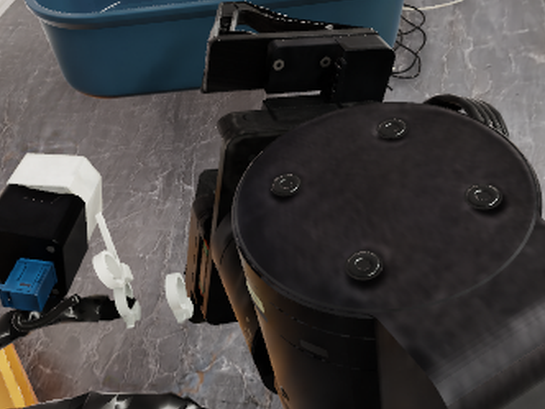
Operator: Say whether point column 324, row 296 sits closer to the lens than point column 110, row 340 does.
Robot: yes
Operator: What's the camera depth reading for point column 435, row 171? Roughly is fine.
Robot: around 13 centimeters
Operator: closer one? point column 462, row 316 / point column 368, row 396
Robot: point column 462, row 316
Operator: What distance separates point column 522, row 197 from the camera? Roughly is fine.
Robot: around 12 centimeters
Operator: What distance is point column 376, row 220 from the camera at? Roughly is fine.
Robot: around 12 centimeters
